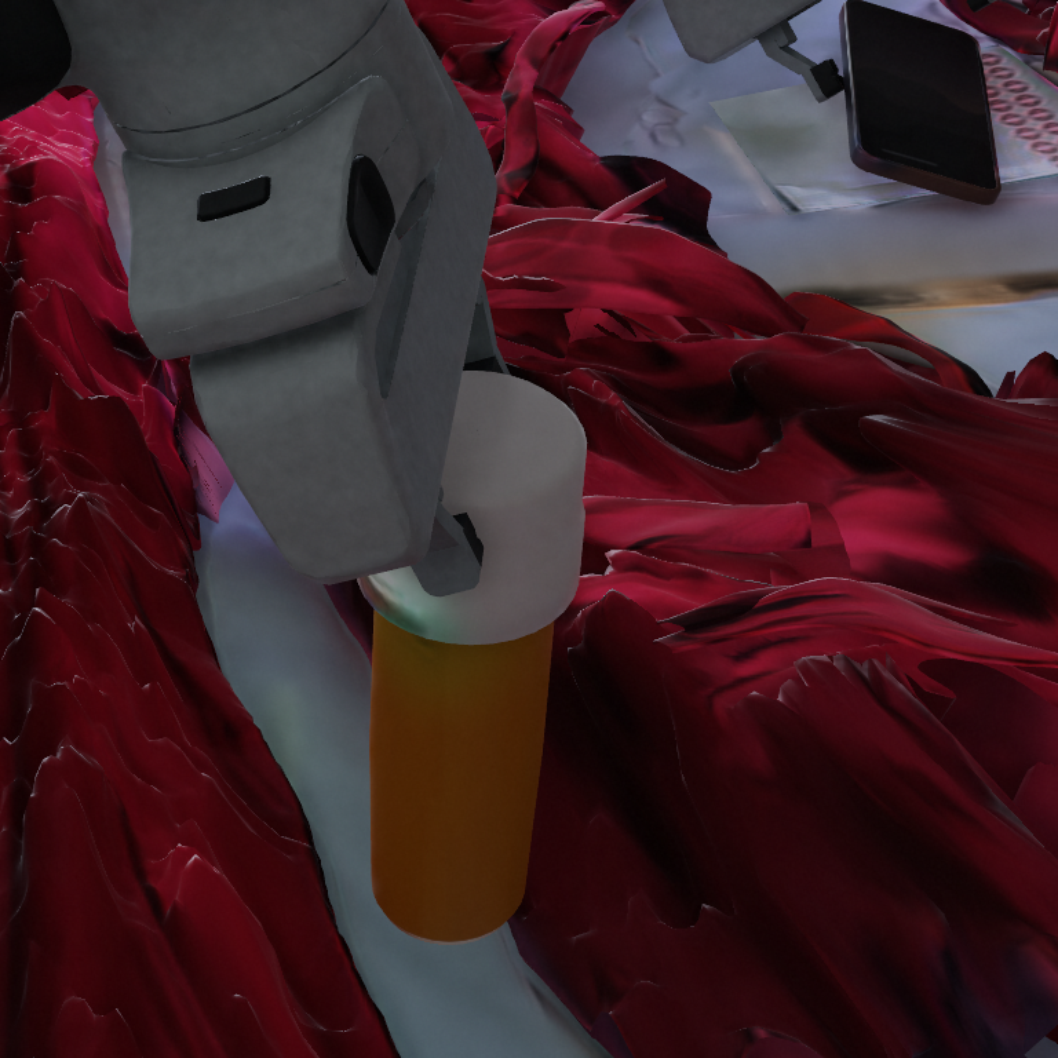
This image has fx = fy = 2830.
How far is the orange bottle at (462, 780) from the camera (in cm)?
94.3
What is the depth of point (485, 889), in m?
0.957
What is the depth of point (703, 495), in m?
1.122
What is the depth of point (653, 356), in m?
1.193
